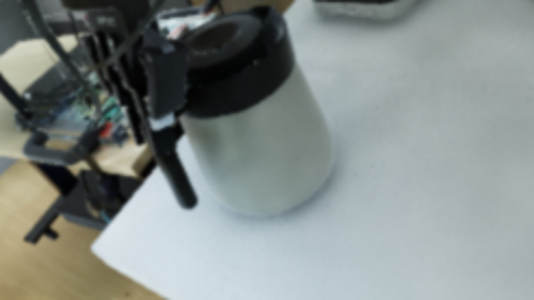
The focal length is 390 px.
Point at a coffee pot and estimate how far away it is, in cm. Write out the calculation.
Position in the image: (231, 138)
Edges: (188, 139), (310, 89)
Size in the image = √((310 − 188)² + (139 − 89)²) = 132 px
Real size ≈ 12.9 cm
Distance = focal length × real size / size in the image = 390 × 12.9 / 132 = 38.1 cm
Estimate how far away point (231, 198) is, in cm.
40.5
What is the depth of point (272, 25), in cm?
37.4
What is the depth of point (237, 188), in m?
0.388
